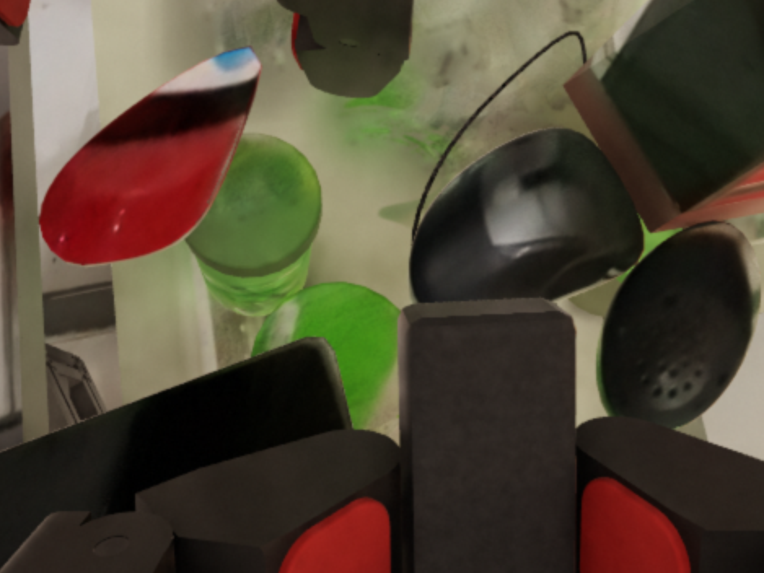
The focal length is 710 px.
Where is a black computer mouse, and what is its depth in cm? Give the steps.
Location: (559, 235)
Edges: (407, 270), (624, 185)
Span in pixels = √((624 - 407)² + (270 - 185)²) = 233 px
Physical span ≈ 12.8 cm
Distance from the camera = focal length × physical span / span in pixels = 710 × 12.8 / 233 = 39.0 cm
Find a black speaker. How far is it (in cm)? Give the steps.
Location: (702, 341)
Edges: (607, 306), (754, 336)
Span in pixels = √((754 - 607)² + (336 - 306)²) = 150 px
Physical span ≈ 7.9 cm
Distance from the camera = focal length × physical span / span in pixels = 710 × 7.9 / 150 = 37.4 cm
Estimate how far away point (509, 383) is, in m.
0.157
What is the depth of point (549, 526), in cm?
16.1
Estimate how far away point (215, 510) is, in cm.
14.3
